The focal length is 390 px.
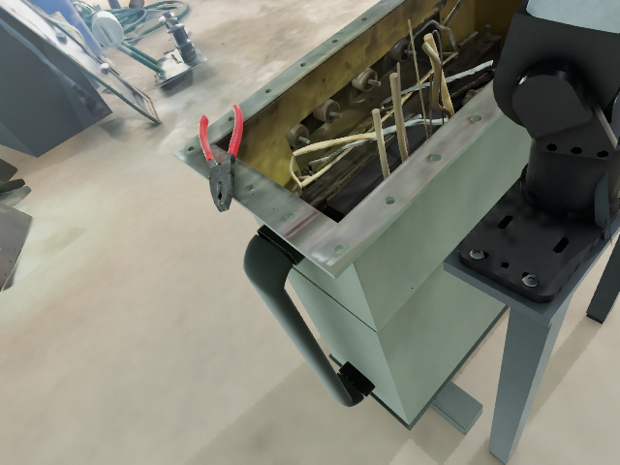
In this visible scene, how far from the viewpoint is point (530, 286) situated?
25.9 cm

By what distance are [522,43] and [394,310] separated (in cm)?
44.1

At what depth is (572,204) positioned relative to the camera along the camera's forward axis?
277 mm

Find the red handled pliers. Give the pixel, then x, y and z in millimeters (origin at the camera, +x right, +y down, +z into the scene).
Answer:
[219, 182], at (-113, -62, 491)

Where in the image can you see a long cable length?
(316,146)

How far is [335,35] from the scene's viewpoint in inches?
26.99

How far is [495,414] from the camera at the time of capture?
2.282 ft

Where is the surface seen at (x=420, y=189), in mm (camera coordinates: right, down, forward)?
(118, -46, 417)

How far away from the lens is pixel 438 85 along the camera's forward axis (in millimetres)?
466

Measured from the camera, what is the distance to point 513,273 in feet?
0.882

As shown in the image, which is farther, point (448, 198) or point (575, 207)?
point (448, 198)

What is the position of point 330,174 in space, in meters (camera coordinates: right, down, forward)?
(0.037, -0.101, 0.691)

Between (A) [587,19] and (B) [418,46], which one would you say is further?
(B) [418,46]

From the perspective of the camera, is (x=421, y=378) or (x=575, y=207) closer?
(x=575, y=207)

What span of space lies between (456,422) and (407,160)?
0.728 metres

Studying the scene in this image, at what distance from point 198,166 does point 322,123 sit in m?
0.350

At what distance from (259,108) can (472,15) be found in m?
0.564

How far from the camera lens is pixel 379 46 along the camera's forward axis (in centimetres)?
70.7

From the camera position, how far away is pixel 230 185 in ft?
1.583

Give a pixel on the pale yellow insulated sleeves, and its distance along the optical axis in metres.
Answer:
(431, 49), 0.432 metres
